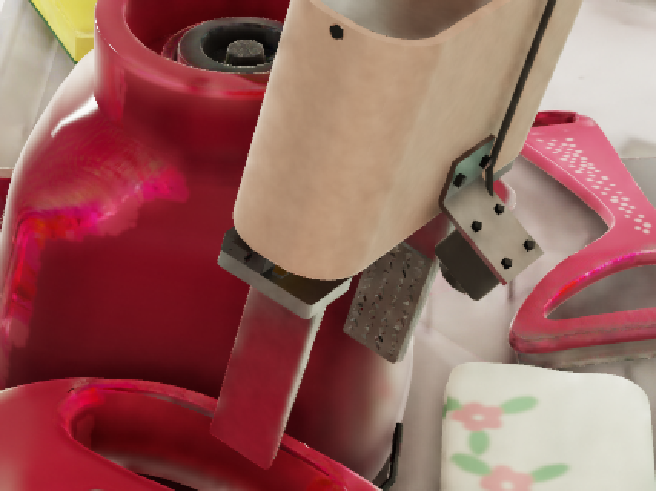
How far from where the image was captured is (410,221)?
836 mm

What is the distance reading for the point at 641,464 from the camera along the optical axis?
105.0 cm

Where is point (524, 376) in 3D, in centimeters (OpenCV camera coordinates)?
(8.6, 5.7, 109.0)

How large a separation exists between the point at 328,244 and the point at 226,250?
4.0 centimetres

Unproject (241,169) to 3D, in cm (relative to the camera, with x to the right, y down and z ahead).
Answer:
(-3.3, -2.9, 95.8)

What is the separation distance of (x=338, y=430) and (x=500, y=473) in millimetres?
78

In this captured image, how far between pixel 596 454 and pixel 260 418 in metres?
0.224

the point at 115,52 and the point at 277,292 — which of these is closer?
the point at 277,292

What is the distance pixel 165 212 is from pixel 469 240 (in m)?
0.161

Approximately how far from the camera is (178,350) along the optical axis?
98.1 centimetres

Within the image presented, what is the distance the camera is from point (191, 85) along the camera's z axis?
0.942 meters

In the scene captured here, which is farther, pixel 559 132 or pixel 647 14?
pixel 647 14

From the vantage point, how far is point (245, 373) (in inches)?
34.27

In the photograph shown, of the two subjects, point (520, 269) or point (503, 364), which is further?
point (503, 364)

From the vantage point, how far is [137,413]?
3.152ft

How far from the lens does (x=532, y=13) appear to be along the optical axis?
2.703 feet

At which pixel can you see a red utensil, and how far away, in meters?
(570,157), 1.237 meters

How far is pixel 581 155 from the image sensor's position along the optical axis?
124.0cm
